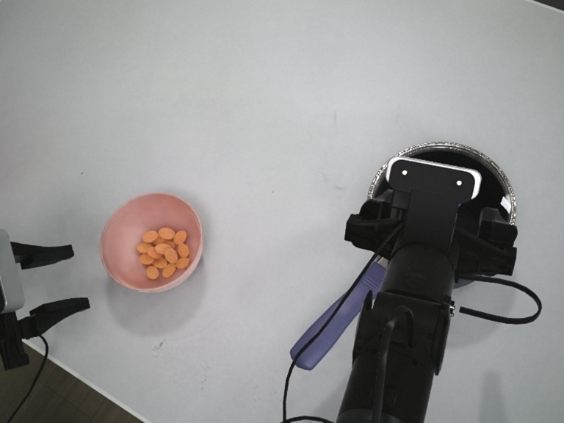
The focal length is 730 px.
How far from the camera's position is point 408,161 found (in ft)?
2.005

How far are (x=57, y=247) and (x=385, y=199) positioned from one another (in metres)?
0.352

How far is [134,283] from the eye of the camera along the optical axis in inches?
36.41

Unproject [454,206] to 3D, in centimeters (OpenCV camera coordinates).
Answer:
(14.2, -0.4, 60.3)

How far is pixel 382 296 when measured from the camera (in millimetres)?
542

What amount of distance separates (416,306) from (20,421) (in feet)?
4.620

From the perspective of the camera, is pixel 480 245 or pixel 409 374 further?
pixel 480 245

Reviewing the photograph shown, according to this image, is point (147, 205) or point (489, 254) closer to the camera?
point (489, 254)

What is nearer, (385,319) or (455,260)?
(385,319)

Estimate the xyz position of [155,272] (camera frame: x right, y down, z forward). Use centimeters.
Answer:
(-16.3, 7.8, 94.5)

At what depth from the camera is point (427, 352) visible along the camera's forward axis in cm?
51.4

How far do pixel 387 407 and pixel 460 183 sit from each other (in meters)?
0.210

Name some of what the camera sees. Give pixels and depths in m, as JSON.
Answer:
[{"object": "pink bowl", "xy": [120, 256], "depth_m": 0.946}]

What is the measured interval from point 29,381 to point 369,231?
4.244 ft

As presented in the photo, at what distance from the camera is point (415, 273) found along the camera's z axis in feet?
1.887

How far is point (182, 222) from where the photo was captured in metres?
0.958

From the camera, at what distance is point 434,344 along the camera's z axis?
52.0cm

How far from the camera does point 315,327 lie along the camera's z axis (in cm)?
78.6
